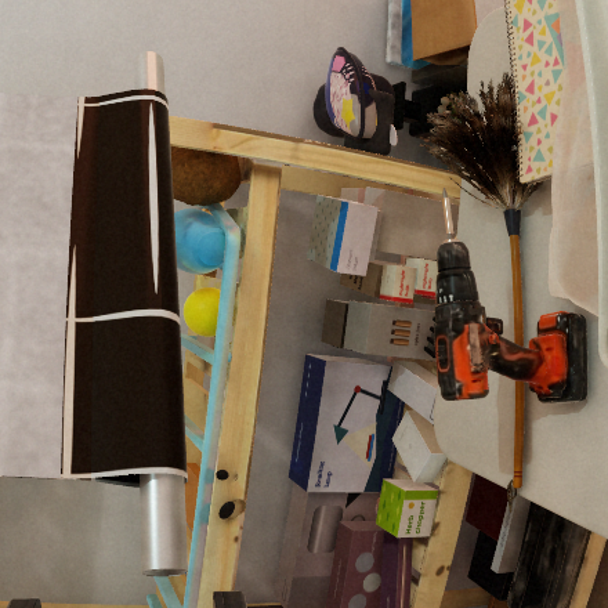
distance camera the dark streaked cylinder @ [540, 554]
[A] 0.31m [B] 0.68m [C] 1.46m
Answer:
C
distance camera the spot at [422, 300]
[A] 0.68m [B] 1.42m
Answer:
B
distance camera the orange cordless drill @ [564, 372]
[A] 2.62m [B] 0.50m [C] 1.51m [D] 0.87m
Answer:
D
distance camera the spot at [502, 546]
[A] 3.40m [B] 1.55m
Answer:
B
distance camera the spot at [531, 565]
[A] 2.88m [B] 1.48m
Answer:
B
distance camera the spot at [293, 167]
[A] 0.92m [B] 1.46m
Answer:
B
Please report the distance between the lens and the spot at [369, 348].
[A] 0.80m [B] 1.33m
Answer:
B
